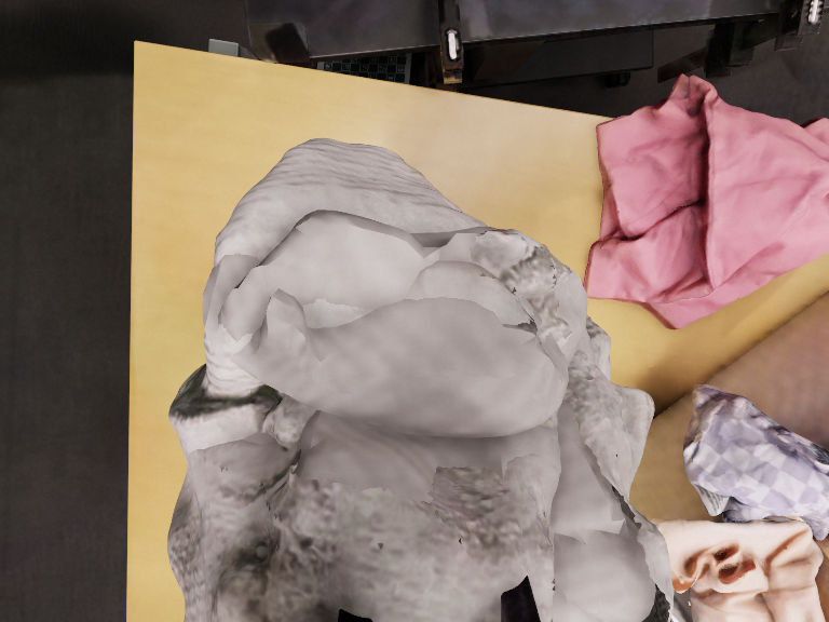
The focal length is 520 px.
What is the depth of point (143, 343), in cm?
49.3
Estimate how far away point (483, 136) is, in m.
0.439
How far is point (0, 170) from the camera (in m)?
1.186
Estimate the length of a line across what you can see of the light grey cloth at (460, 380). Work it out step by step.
Real size ~ 12.9 cm
Edge pixels: (185, 380), (609, 380)
Size in pixels = 609 - 185 = 424 px
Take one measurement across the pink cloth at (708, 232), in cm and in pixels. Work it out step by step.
Real size ~ 18.0 cm
Edge pixels: (702, 317), (719, 97)
Size in pixels = sqrt((719 - 702)**2 + (317 - 97)**2) = 221 px
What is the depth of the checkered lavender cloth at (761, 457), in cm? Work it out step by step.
Real size ~ 7.0 cm
Edge pixels: (749, 520), (769, 417)
Size in pixels = sqrt((769 - 749)**2 + (520 - 417)**2) = 105 px
Distance = focal length * real size / size in pixels = 520 * 7.0 / 105 = 34.7 cm
